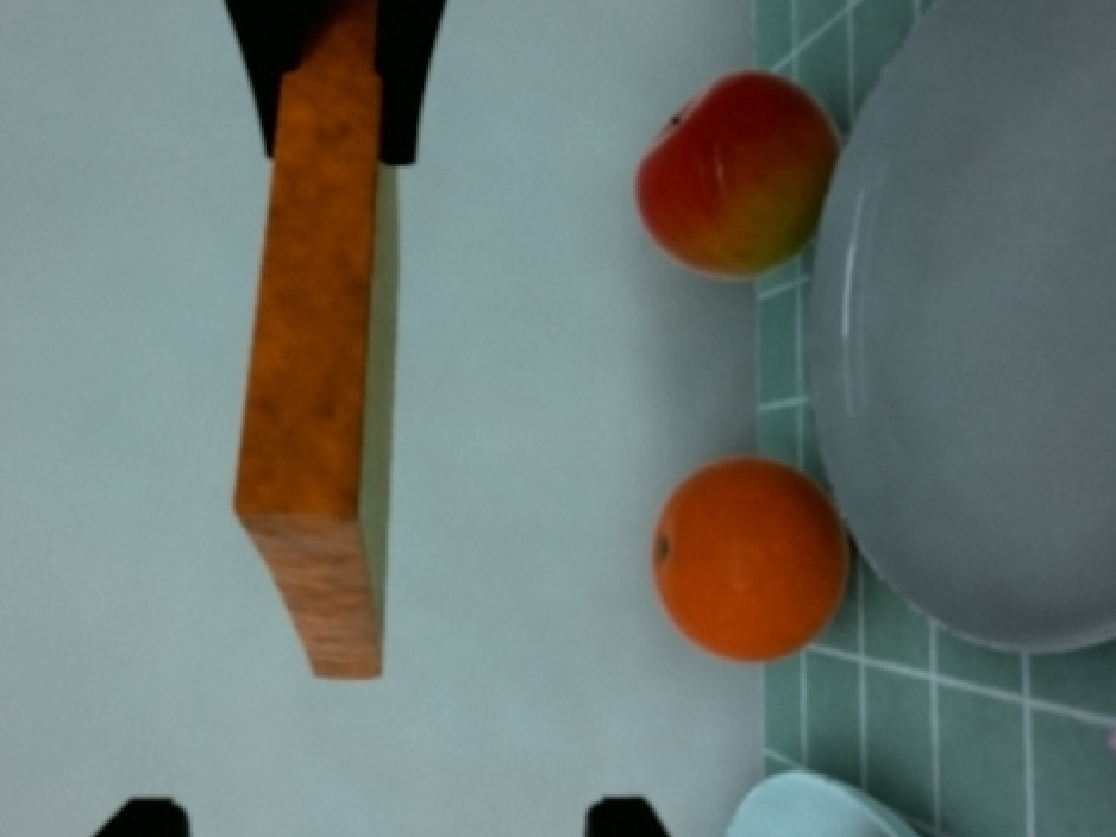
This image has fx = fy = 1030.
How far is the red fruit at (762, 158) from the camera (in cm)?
34.3
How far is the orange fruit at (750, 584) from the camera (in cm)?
35.8
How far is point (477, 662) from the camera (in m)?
0.41
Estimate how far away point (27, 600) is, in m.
0.38
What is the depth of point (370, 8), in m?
0.16
